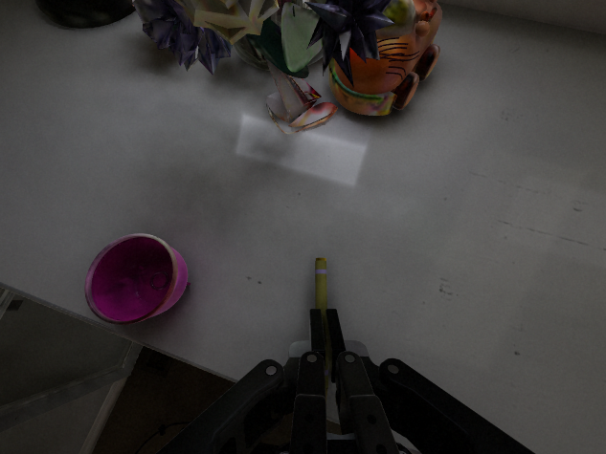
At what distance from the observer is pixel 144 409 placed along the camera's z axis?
3.546 feet

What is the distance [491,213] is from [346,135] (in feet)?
0.473

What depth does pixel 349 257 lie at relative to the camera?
19.3 centimetres

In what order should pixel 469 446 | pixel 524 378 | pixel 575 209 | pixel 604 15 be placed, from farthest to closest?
1. pixel 604 15
2. pixel 575 209
3. pixel 524 378
4. pixel 469 446

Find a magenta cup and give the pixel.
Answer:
(121,277)

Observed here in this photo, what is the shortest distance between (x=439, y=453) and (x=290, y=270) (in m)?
0.129

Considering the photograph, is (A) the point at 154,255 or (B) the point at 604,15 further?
(B) the point at 604,15

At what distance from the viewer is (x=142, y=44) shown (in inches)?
10.41

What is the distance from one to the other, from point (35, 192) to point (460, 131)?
0.394 meters

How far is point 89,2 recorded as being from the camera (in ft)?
0.848

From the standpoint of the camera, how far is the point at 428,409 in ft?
0.299

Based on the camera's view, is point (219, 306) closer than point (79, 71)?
Yes

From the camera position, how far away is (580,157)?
0.218 m

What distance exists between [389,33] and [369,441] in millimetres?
253

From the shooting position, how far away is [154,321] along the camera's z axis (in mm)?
180

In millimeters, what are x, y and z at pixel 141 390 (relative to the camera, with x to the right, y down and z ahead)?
(-750, 758, 1103)

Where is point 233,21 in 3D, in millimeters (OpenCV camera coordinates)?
(-26, -77, 89)

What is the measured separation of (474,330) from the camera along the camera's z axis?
6.94 inches

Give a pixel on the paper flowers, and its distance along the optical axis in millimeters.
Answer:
[257, 26], 94 millimeters
